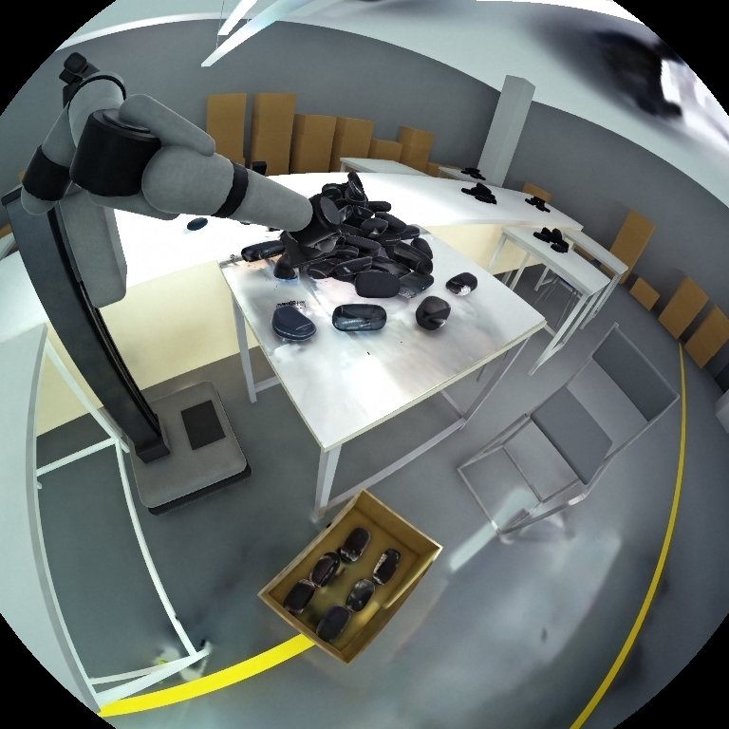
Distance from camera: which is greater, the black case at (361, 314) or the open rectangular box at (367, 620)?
The open rectangular box.
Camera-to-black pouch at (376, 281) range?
~83.7 cm.
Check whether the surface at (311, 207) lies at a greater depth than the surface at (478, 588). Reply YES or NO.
NO.
